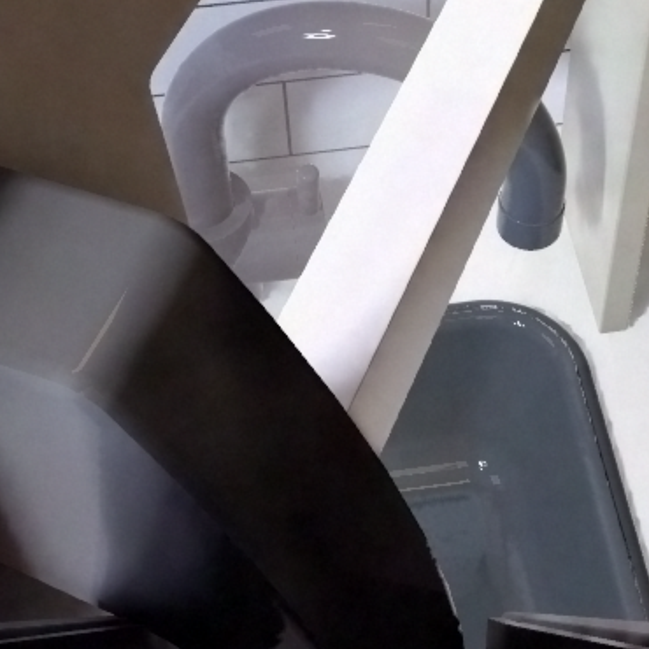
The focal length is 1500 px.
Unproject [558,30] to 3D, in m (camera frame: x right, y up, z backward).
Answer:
(0.036, 0.045, -0.230)

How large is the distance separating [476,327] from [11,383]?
454 millimetres

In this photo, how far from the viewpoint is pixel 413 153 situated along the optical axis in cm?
20.0

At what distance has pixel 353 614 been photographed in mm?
93

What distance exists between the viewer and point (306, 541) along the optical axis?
0.088 meters

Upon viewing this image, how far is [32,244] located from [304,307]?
106 millimetres

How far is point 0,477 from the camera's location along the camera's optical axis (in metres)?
0.089

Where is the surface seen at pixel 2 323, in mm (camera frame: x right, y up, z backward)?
(-17, 0, -79)

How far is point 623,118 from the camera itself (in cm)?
44.7

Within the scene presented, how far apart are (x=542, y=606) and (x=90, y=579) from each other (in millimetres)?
443

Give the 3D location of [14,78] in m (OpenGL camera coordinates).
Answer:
(-0.018, 0.015, -0.089)

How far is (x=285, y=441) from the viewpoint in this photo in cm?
8.7

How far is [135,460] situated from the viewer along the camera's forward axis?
0.079 metres

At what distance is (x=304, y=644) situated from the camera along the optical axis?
0.091 m

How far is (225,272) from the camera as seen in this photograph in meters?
0.083
